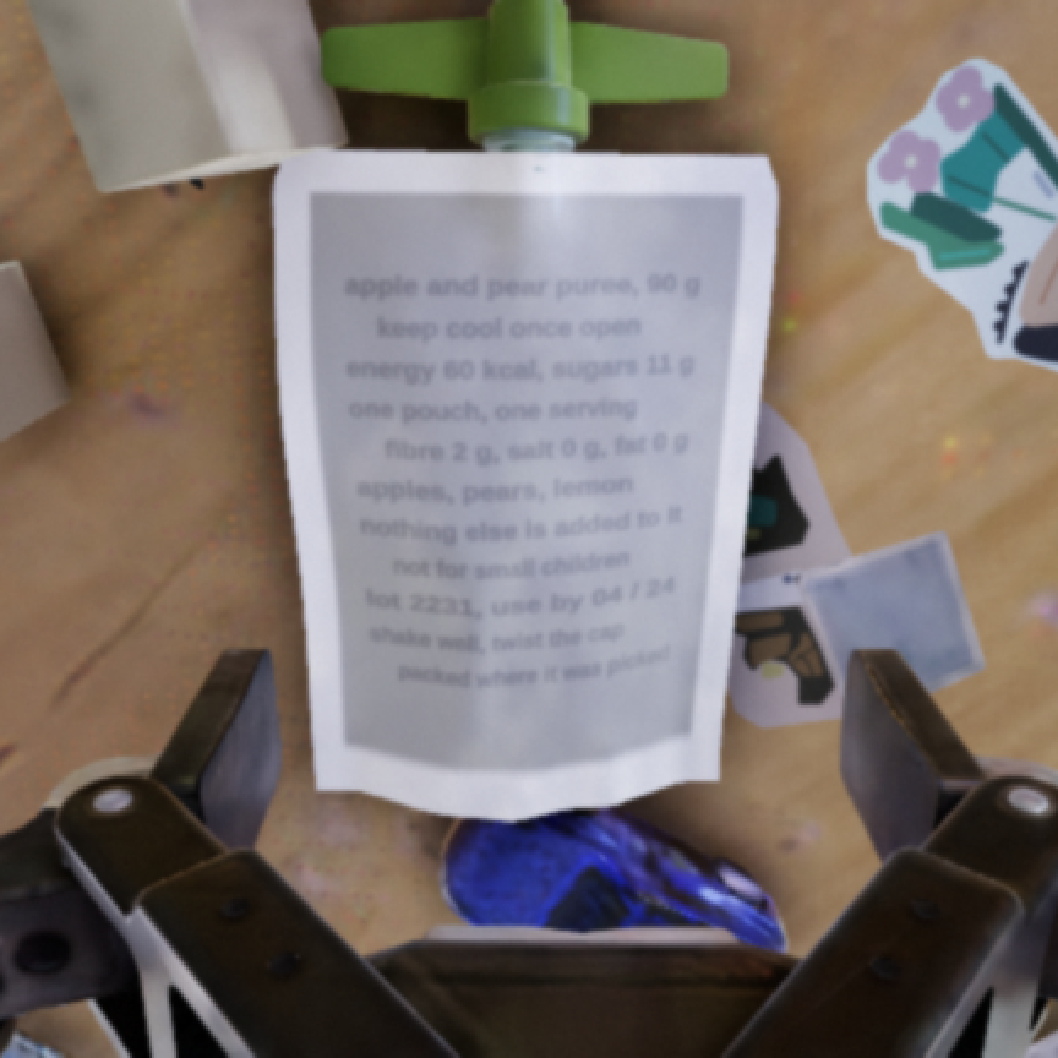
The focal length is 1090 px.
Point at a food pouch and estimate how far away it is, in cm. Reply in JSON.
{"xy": [515, 287], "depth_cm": 17.2}
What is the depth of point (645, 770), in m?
0.199
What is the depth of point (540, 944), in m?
0.103
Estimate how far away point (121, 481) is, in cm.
20.2
